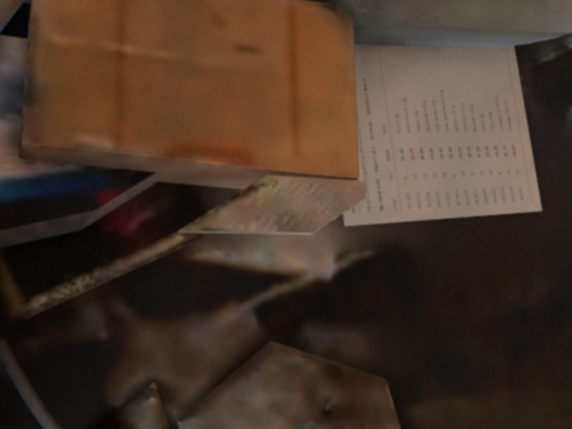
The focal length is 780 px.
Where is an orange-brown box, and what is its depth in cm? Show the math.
Pixel: (232, 100)
Edge pixels: (25, 81), (358, 133)
Apparent span = √((358 − 25)² + (133 − 81)²) = 337 px
Physical span ≈ 16.1 cm
Distance = focal length × physical span ÷ apparent span = 780 × 16.1 ÷ 337 = 37.3 cm
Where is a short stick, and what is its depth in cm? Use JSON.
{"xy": [101, 274], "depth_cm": 34.7}
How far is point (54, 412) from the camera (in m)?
0.409
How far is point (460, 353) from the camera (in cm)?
51.4
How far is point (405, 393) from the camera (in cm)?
49.2
